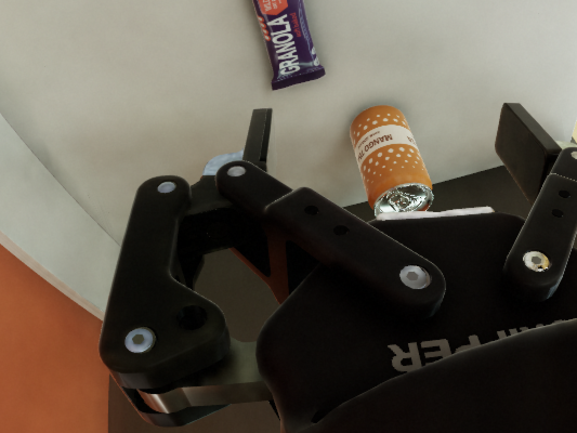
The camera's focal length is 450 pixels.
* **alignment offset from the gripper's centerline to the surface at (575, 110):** right: 0.294 m, then down: 0.129 m
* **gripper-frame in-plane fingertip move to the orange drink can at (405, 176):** right: 0.051 m, then down: 0.128 m
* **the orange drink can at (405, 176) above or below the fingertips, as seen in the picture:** below
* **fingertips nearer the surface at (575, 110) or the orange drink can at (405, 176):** the orange drink can at (405, 176)
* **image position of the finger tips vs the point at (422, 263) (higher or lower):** higher
